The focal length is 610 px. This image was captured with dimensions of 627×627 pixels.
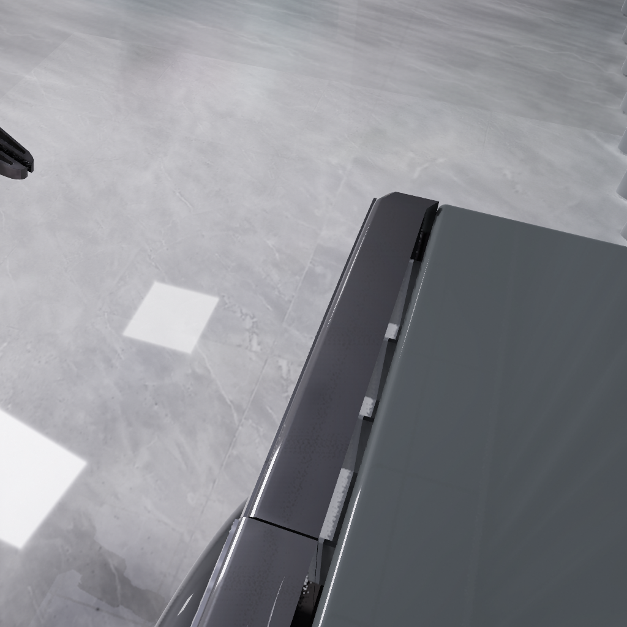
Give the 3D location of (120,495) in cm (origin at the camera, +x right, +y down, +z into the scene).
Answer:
(-35.0, 33.0, 111.7)

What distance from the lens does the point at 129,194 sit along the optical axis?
1.62 m

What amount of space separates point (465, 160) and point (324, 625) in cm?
168.5

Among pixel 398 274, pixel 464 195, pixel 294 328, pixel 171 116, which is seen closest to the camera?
pixel 398 274

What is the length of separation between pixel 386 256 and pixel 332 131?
1.57m

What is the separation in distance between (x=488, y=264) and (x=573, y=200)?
1482mm

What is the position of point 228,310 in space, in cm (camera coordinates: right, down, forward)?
(-19.3, -0.8, 139.0)

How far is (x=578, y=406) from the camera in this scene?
11.14 inches

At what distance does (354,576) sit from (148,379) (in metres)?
1.10

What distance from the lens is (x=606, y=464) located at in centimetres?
26.5

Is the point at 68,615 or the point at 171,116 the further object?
the point at 171,116

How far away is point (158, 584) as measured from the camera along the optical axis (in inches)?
40.30

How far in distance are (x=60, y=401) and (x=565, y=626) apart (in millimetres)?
1174

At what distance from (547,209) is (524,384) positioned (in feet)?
4.85

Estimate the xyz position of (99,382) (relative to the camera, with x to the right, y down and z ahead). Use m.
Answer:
(-0.440, 0.142, 1.263)

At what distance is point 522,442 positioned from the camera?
271 mm

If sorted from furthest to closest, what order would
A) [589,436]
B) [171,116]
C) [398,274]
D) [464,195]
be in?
[171,116] → [464,195] → [398,274] → [589,436]

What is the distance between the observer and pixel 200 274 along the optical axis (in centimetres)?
145.5

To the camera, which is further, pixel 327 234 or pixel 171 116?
pixel 171 116

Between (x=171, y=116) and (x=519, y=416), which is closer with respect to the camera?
(x=519, y=416)

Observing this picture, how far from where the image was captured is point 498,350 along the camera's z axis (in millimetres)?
302

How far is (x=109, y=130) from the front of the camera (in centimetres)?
179.5

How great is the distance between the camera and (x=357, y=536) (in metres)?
0.24
